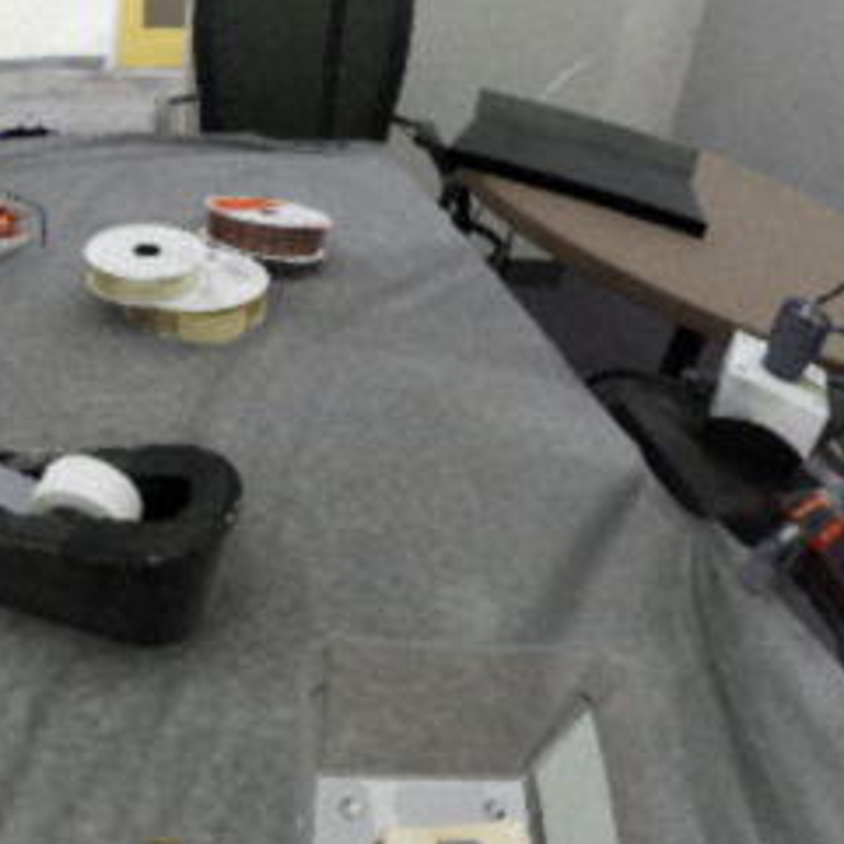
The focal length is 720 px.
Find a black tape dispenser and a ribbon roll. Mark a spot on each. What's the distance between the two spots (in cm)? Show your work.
Black tape dispenser: pixel (131, 579), depth ≈ 23.4 cm
Ribbon roll: pixel (173, 271), depth ≈ 43.7 cm
Offset across the image ≈ 14.3 cm
Depth offset = 43.7 - 23.4 = 20.3 cm
Total distance = √(offset across the image² + depth offset²) = √(14.3² + 20.3²) = 24.8 cm
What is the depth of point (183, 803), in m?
0.215
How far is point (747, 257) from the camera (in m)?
0.829
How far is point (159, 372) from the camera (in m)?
0.420
